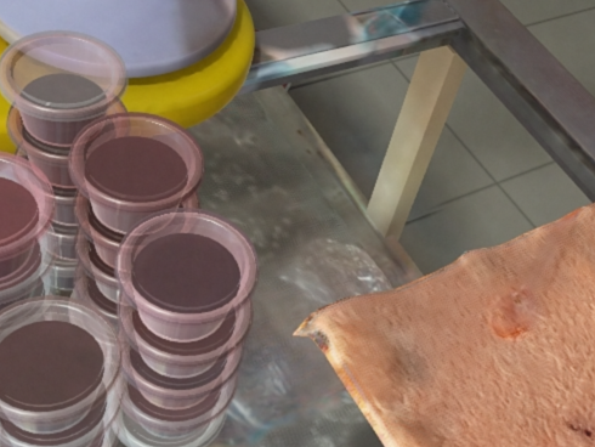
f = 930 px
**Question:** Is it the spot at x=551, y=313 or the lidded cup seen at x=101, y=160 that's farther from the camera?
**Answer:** the spot at x=551, y=313

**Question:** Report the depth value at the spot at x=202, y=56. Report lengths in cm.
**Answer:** 51.1 cm

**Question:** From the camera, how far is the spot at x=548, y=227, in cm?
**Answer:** 50.6 cm

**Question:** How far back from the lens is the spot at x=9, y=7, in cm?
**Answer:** 49.9 cm

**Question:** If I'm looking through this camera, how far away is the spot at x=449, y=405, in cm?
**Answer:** 42.3 cm

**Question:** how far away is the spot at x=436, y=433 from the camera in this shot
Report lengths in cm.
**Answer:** 41.2 cm

